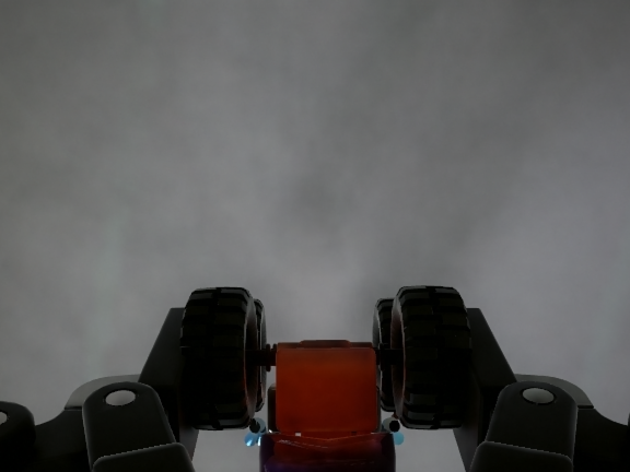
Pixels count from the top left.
Pixel [41, 238] to the purple toy car at [363, 374], how far? Roughly 12.5 cm in a straight line.
Depth of pixel [114, 44] minus depth of pixel [235, 343]? Looks like 8.0 cm.
What's the distance to the purple toy car at [363, 374] from the camera position? Depth: 14.5 cm.
